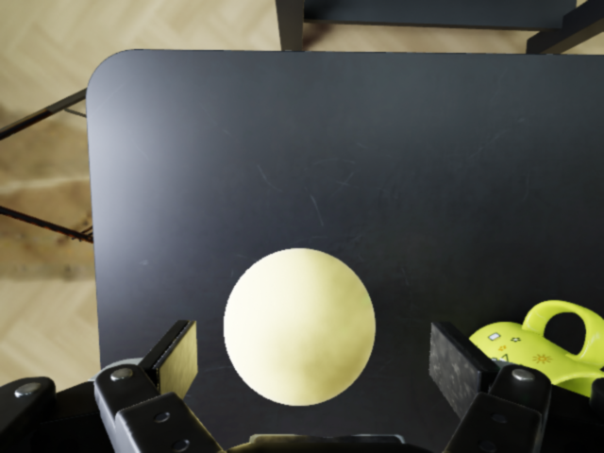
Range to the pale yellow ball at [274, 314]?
Approximately 0.143 meters.

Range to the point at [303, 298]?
Approximately 0.145 meters.

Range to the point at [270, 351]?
Approximately 0.142 meters.

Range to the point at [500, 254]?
Approximately 0.323 meters.

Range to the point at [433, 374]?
Approximately 0.127 meters.

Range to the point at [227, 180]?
Approximately 0.314 meters.

